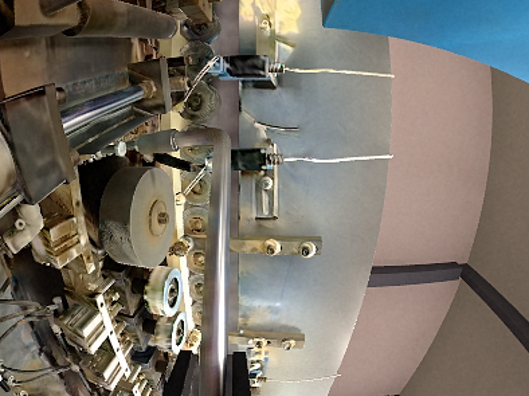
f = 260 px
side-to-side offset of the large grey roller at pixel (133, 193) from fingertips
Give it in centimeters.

left: 9.2 cm

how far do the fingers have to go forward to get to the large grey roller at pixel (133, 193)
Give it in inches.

5.5 in

